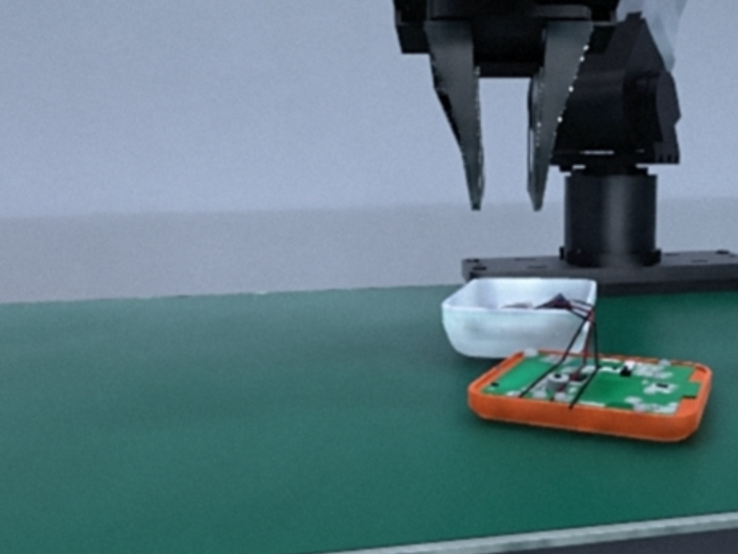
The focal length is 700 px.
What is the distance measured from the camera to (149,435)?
0.245 meters

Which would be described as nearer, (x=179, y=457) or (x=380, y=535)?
(x=380, y=535)

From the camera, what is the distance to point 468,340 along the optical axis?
0.976ft

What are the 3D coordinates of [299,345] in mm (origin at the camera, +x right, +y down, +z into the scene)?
(-31, 34, 352)

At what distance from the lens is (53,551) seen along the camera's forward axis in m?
0.174

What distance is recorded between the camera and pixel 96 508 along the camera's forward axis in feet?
0.638

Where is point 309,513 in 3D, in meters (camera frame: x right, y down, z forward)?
(-0.014, 0.059, 0.180)

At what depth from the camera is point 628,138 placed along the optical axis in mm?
395

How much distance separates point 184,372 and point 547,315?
15.6 cm

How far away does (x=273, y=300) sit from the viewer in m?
0.475

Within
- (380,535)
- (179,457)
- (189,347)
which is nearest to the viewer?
(380,535)

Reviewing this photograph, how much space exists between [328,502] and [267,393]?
100mm

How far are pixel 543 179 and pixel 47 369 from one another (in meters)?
0.234

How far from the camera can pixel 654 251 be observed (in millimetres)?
428

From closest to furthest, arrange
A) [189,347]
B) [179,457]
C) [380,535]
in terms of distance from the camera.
[380,535]
[179,457]
[189,347]

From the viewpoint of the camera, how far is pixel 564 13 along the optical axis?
0.966ft

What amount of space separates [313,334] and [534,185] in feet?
0.455

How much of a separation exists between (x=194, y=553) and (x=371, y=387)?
0.120m

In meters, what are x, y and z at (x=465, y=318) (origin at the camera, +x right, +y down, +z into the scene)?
(0.043, 0.018, 0.294)

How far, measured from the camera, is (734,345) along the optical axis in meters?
0.300

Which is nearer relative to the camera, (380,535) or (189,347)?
(380,535)
